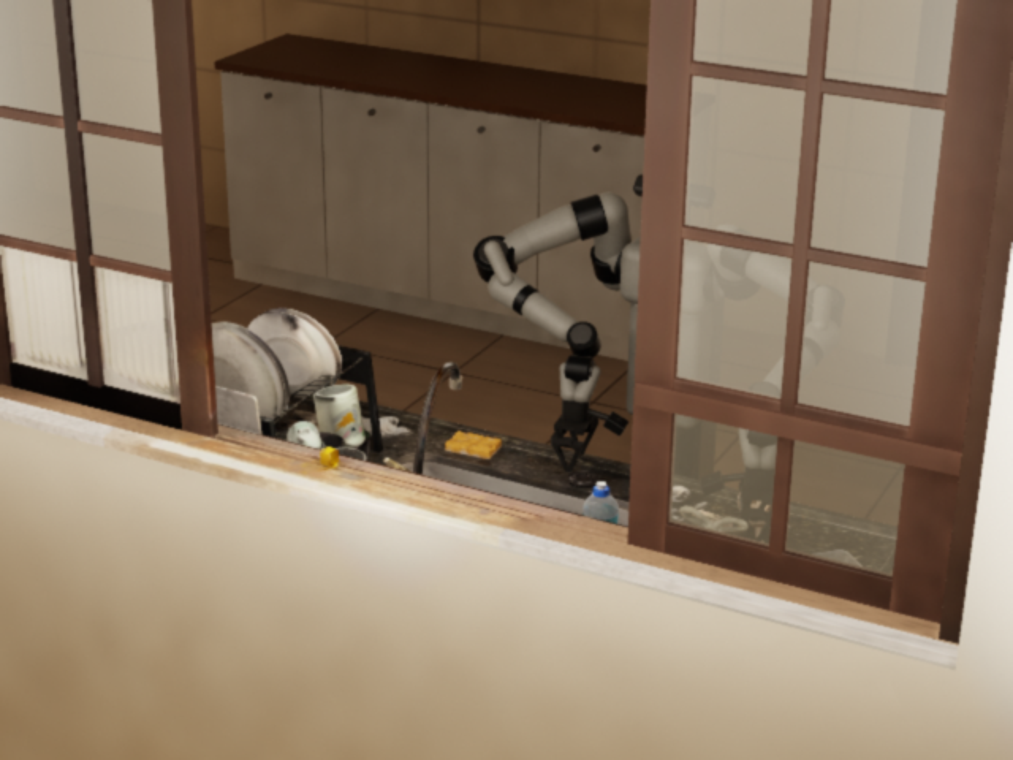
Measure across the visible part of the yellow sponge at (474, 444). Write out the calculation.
Real span ≈ 11.0 cm
Edge pixels: (448, 440), (496, 449)
Span in pixels = √((496 − 448)² + (449 − 440)²) = 49 px
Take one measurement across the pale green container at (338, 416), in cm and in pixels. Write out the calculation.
Real span ≈ 8.8 cm
Edge pixels: (318, 420), (360, 413)
Span in pixels = √((360 − 318)² + (420 − 413)²) = 43 px
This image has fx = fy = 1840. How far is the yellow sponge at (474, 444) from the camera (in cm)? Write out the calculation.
Distance = focal length × real span / span in pixels = 1840 × 11.0 / 49 = 413.1 cm
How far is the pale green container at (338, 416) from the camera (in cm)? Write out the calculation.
Distance = focal length × real span / span in pixels = 1840 × 8.8 / 43 = 376.6 cm
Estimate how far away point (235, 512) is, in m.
3.46
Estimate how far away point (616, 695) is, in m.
3.20
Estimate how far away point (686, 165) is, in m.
2.86
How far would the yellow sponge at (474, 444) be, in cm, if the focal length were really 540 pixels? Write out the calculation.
Distance = focal length × real span / span in pixels = 540 × 11.0 / 49 = 121.2 cm
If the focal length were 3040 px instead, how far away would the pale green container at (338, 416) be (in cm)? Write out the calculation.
Distance = focal length × real span / span in pixels = 3040 × 8.8 / 43 = 622.1 cm
